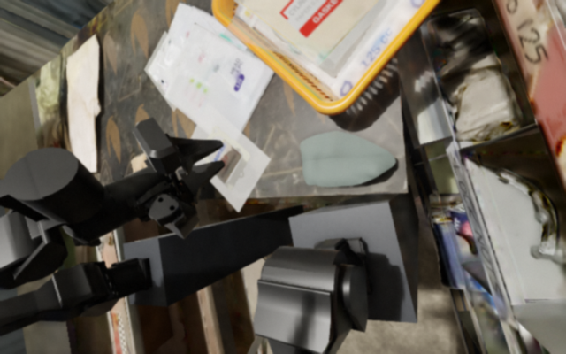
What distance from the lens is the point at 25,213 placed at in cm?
23.5

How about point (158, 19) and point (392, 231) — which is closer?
point (392, 231)

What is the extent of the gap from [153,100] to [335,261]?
51.0 cm

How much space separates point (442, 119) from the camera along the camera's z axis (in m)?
0.330

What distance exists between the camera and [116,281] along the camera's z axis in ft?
1.528

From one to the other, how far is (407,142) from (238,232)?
588 mm

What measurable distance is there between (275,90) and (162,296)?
0.471 meters

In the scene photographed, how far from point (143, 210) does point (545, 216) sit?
21.08 inches

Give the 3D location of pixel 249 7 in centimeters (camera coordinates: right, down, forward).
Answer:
(-4.3, -22.0, 31.5)

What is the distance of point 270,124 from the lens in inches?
14.67

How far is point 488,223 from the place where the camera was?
350 mm

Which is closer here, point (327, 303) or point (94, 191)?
point (327, 303)

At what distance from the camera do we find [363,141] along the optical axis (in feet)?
0.971

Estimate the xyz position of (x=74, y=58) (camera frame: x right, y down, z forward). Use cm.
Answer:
(-60.9, -34.5, 70.7)

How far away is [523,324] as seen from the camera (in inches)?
11.78

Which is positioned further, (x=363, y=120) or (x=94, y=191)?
(x=363, y=120)

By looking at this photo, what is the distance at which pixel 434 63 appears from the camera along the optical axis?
14.29 inches
